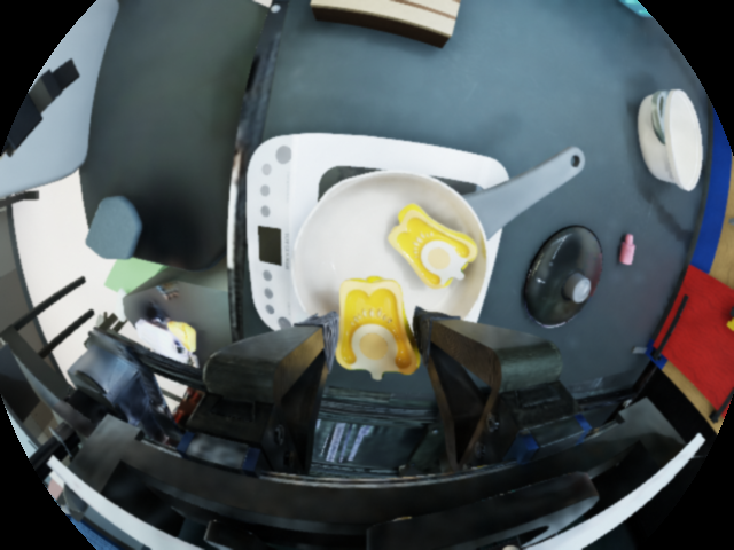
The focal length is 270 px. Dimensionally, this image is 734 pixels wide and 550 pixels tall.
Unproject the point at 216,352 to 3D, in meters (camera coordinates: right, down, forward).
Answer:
(-0.038, 0.020, 0.058)

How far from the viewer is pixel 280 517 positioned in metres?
0.030

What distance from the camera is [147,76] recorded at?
0.284 metres

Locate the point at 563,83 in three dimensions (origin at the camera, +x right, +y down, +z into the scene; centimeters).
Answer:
(17.8, -17.4, 14.8)

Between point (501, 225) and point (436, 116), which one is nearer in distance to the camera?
point (501, 225)

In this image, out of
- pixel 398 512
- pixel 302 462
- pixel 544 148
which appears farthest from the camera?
pixel 544 148

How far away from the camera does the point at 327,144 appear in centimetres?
14.9

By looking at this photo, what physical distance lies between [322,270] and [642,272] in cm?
41.2

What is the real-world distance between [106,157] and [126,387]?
50.4cm

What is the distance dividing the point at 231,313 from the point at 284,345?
19.6 centimetres

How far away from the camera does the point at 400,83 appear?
0.523ft

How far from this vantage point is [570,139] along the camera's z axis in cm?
17.0

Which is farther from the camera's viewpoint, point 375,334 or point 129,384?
point 129,384

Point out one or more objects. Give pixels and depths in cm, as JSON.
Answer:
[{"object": "yellow food", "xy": [437, 249], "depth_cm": 14.9}]

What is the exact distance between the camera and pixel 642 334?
27.0 cm

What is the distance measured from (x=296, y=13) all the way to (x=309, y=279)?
8.38 inches

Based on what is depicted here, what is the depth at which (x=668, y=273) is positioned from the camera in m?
0.226

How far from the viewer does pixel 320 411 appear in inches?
10.27
